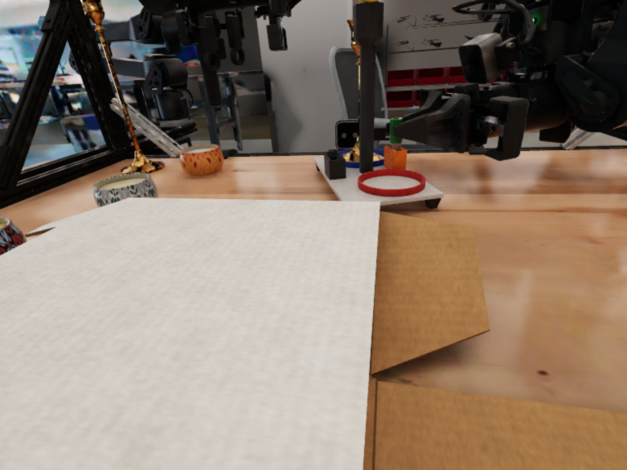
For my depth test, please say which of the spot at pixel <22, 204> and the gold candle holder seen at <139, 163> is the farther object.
the gold candle holder seen at <139, 163>
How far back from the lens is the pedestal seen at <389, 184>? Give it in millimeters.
approximately 343 mm
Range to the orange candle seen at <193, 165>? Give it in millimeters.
approximately 460 mm
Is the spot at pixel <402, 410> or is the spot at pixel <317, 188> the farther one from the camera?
the spot at pixel <317, 188>
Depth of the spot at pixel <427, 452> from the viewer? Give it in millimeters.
approximately 123 mm
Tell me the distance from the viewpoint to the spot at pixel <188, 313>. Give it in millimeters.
approximately 127 mm
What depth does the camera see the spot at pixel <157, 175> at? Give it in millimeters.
approximately 498 mm
